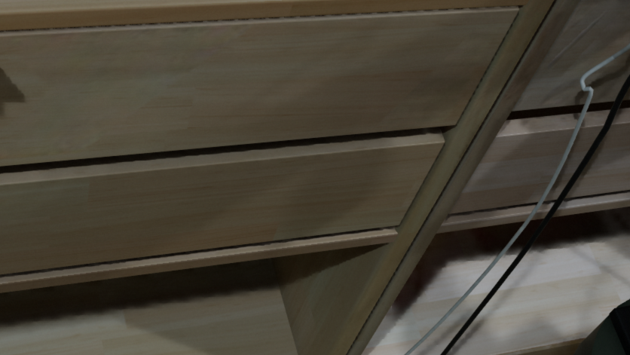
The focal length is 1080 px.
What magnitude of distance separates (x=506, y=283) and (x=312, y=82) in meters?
0.76

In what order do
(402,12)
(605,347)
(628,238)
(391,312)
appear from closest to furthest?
1. (605,347)
2. (402,12)
3. (391,312)
4. (628,238)

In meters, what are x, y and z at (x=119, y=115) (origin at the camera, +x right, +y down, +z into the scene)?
(-0.126, -0.040, 0.703)

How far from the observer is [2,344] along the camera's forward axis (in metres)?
1.22

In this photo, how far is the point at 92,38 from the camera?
632mm

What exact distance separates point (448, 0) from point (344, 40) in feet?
0.23

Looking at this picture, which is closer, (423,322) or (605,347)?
(605,347)

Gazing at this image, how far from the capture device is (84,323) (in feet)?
4.12

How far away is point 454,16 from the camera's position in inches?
27.68

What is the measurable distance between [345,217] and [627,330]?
36.6cm

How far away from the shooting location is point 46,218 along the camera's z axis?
31.08 inches

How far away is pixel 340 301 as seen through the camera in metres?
1.12

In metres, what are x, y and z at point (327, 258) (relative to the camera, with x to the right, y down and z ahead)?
(0.013, 0.086, 1.149)

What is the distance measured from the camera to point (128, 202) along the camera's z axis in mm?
799

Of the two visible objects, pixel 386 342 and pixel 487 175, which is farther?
pixel 386 342

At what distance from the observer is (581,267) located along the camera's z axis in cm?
145.1

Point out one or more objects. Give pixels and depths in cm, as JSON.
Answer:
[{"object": "white cable", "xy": [588, 99], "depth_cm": 77.6}]

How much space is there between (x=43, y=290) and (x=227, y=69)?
0.66 m
